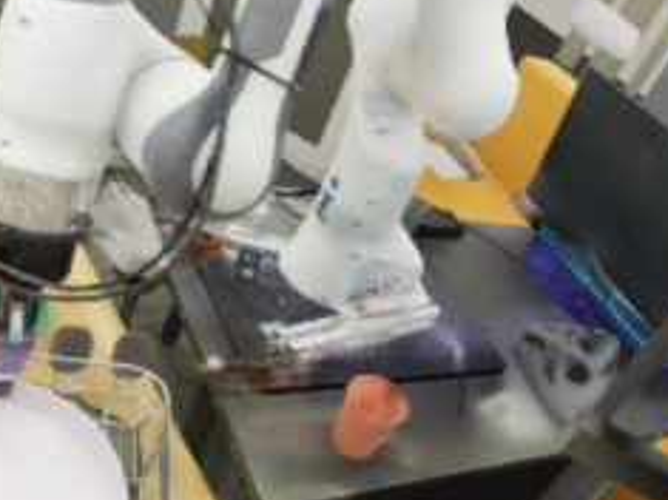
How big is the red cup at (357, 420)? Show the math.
Real span ≈ 10.2 cm
Edges: (335, 443), (394, 383)
Span in the image = √((394 − 335)² + (443 − 383)²) = 84 px
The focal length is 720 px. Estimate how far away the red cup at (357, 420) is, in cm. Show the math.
Depth = focal length × real span / span in the image = 720 × 10.2 / 84 = 87.4 cm
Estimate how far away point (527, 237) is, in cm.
161.0
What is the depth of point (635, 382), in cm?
102.2
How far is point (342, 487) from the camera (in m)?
0.83
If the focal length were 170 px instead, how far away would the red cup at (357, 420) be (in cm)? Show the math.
Depth = focal length × real span / span in the image = 170 × 10.2 / 84 = 20.6 cm
